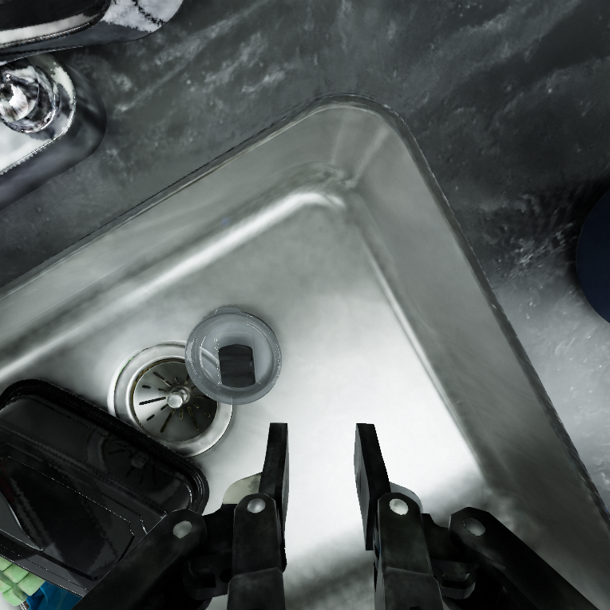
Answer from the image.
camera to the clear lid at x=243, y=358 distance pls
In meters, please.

Depth: 0.352 meters.

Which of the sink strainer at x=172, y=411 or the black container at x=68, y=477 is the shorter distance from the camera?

The black container is in front.

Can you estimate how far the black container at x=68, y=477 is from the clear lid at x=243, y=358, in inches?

approx 6.9 inches

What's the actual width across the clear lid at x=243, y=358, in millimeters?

Maybe 88 millimeters.

